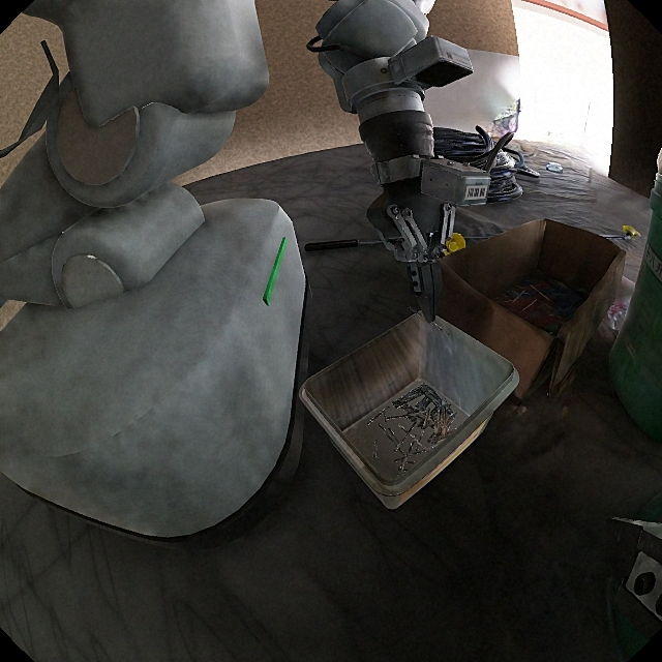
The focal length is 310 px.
The segment joining the thin pole seen at (338,245) and the translucent plastic container seen at (429,354) has a length of 52 cm.
The segment joining the point at (8,293) and the brown cardboard box seen at (557,252) has a length of 100 cm.
The segment joining the point at (65,169) and the point at (644,419) has a length of 77 cm.
The segment joining the point at (126,127) and the point at (38,189) has a length of 15 cm.
The segment joining the point at (535,175) and the point at (72,493) has a length of 175 cm.
